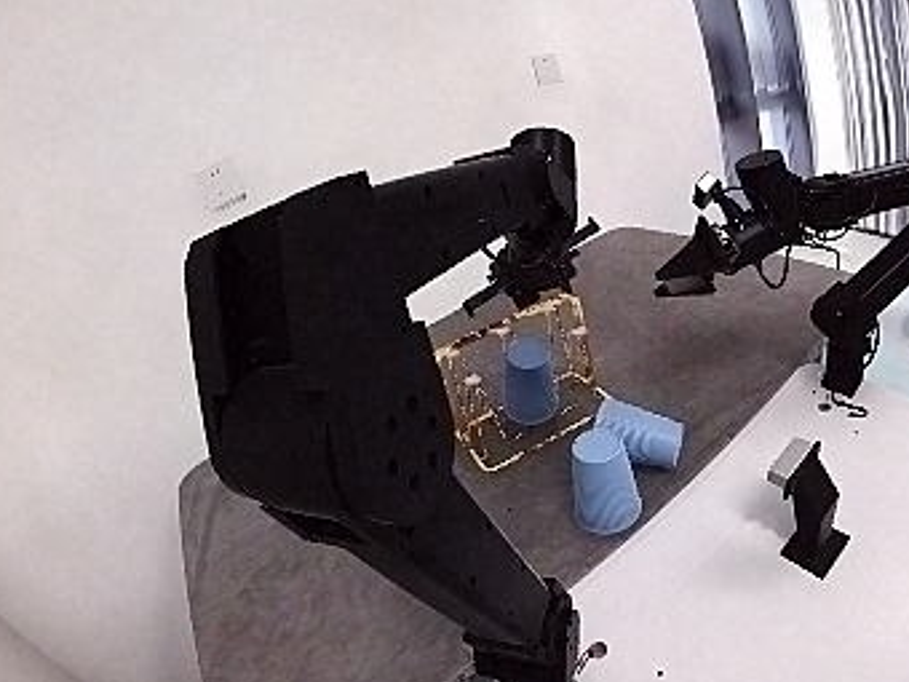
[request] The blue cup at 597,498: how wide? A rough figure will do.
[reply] ~7 centimetres
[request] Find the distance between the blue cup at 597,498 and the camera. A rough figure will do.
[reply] ~53 centimetres
